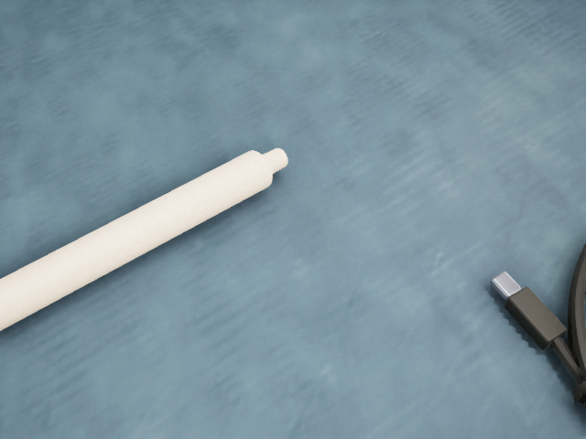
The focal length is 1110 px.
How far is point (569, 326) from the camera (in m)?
0.28
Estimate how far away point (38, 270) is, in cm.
26.6
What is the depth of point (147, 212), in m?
0.28
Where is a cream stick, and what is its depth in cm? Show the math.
Pixel: (161, 211)
Edges: (127, 214), (147, 251)
Size in pixels = sqrt((147 - 127)**2 + (251 - 214)**2) = 42 px
True size ~ 1.1 cm
Distance = focal length * true size / size in pixels = 1110 * 1.1 / 42 = 29.1 cm
